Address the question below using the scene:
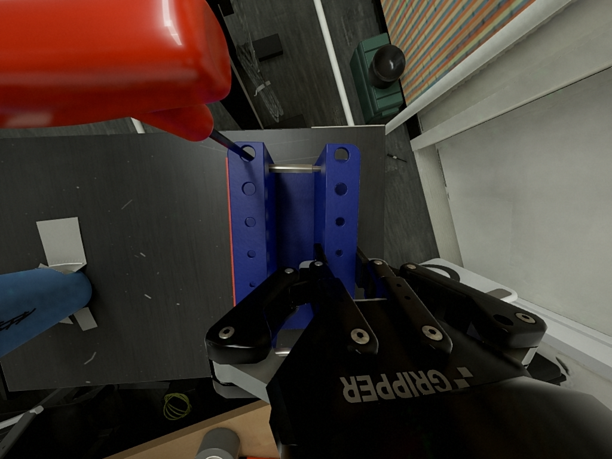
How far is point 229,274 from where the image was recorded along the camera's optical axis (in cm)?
23.8

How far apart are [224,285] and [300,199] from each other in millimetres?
146

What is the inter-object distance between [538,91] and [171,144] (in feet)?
3.07

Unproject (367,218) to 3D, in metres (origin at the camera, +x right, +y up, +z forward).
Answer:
(0.076, 0.014, 0.235)

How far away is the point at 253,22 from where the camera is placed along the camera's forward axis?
3.384 feet

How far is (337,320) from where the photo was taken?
70 mm

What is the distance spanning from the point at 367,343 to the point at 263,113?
4.199 feet

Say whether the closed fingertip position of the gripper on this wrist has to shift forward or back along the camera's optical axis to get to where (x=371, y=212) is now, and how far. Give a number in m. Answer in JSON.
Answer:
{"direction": "forward", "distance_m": 0.069}

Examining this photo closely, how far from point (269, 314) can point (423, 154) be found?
1.38 meters

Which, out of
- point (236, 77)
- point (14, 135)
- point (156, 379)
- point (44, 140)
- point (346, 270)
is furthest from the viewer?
point (14, 135)

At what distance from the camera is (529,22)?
12.61 inches

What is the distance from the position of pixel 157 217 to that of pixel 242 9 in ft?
1.10

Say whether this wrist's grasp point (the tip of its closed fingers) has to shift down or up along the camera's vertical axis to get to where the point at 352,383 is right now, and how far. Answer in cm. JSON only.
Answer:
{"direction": "down", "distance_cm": 2.4}

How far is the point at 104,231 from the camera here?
225mm

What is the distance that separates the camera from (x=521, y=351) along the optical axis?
0.07m

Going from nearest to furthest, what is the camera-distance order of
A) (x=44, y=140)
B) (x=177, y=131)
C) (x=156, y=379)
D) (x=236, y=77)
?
1. (x=177, y=131)
2. (x=44, y=140)
3. (x=156, y=379)
4. (x=236, y=77)

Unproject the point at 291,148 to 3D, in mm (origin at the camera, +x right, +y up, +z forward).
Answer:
(-17, 94, 220)

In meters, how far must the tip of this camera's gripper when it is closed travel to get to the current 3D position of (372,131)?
0.15

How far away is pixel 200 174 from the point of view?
22.0 cm

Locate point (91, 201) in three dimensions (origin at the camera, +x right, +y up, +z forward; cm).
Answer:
(-24.7, 3.3, 22.0)

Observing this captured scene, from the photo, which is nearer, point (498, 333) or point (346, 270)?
point (498, 333)

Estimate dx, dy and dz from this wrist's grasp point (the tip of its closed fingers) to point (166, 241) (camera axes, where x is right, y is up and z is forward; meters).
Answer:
(-0.192, 0.005, 0.064)

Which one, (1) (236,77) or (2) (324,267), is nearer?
(2) (324,267)

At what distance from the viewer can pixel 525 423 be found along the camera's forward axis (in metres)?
0.03

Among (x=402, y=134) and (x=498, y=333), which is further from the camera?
(x=402, y=134)

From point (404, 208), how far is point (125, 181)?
4.233ft

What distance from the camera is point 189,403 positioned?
108.7cm
